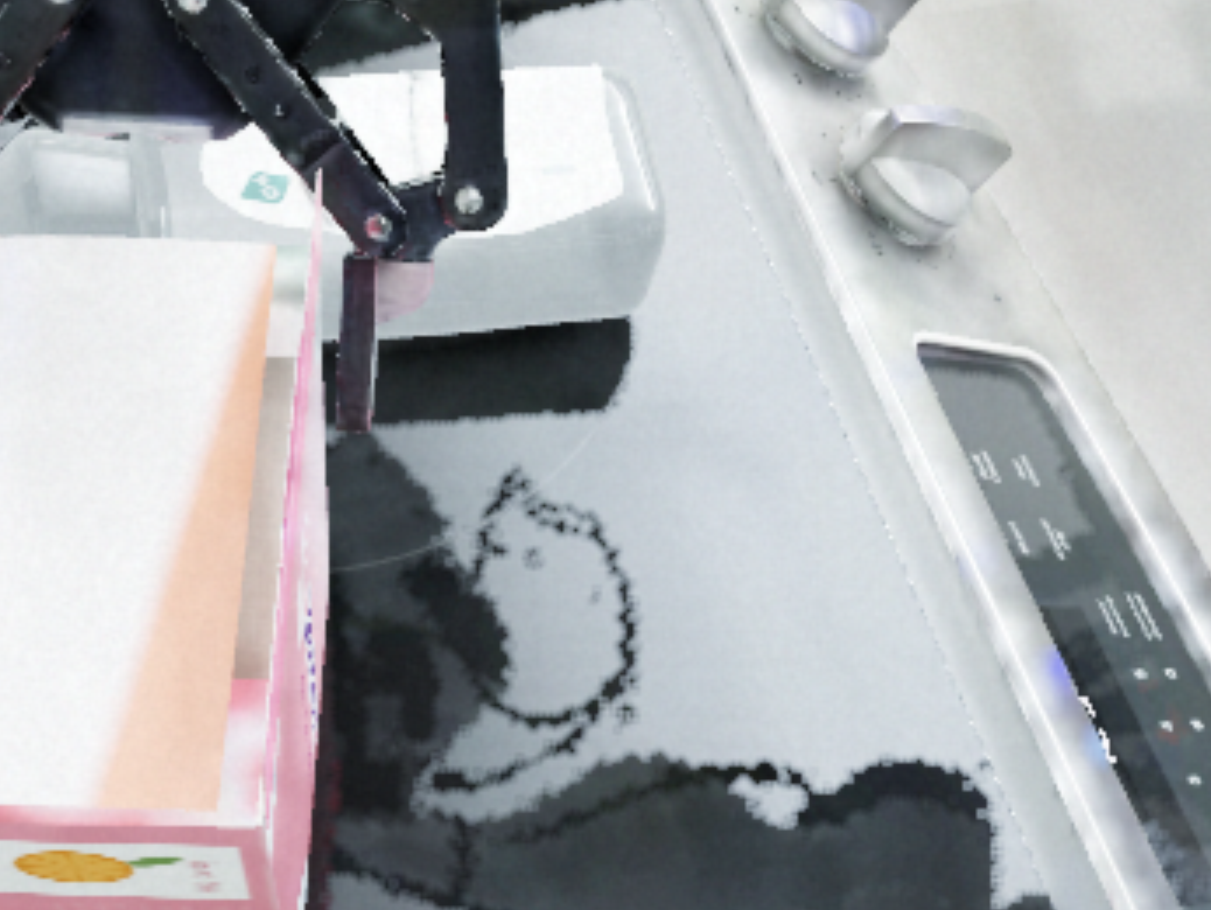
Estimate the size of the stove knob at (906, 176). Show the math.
Real size ~ 4.2 cm
Opposite edges: (880, 216), (955, 105)
Size in pixels = sqrt((955 - 880)**2 + (216 - 105)**2) = 134 px
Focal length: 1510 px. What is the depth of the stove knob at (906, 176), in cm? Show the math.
Depth = focal length * real size / size in pixels = 1510 * 4.2 / 134 = 47.3 cm
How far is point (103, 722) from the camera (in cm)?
25.7
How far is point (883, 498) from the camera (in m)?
0.457
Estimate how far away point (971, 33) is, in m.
1.824
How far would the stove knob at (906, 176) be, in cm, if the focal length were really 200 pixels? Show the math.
Depth = focal length * real size / size in pixels = 200 * 4.2 / 134 = 6.3 cm
